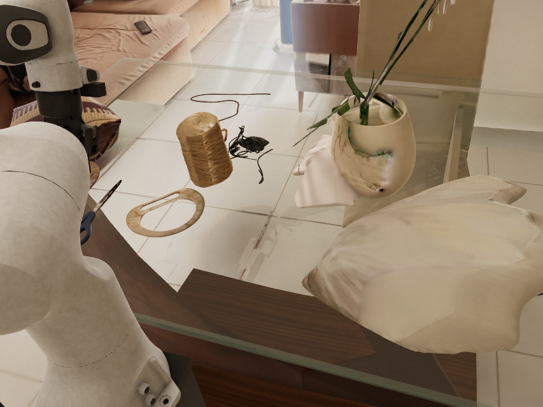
> what depth is the potted orchid located at <368, 150> at
(in millimetres) Leave out the unit.
911
> I need to know: is the plastic bag located at <475, 245> nearer the camera than the marbled ring handle located at <134, 213> is?
Yes
> Depth to the point at <448, 50>, please. (in millimetres) Leave out the unit.
1494
> Depth estimate for the scissors located at <90, 217>, please. (in millimetres) Leave out the unit.
1004
